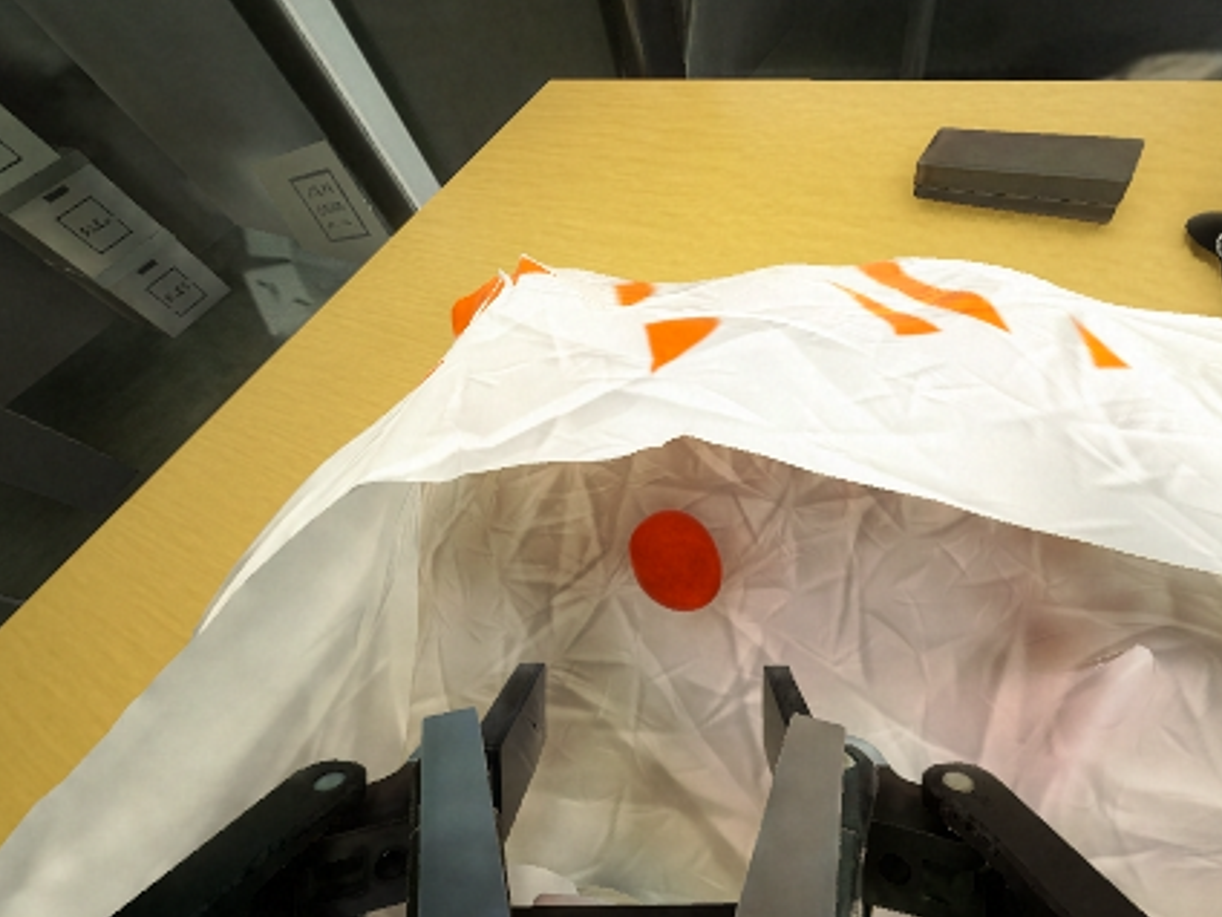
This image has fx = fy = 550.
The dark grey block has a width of 0.059 m.
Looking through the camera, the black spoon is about 0.322 m away.
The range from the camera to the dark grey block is 0.343 m.
